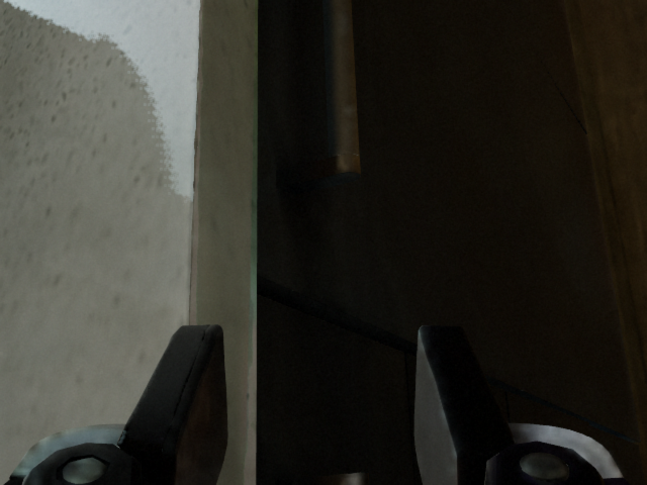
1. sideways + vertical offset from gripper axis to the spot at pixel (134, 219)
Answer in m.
left: 0.065 metres, down: 0.015 metres
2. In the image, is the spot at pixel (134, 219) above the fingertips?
yes
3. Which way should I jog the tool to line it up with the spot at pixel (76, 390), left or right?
left
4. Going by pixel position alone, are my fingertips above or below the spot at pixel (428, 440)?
above
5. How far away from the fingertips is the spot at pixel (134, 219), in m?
0.158 metres
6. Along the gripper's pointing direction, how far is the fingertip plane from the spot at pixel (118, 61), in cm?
19.4 centimetres
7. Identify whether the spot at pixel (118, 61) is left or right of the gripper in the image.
left
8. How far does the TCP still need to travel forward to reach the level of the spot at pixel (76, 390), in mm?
117 millimetres
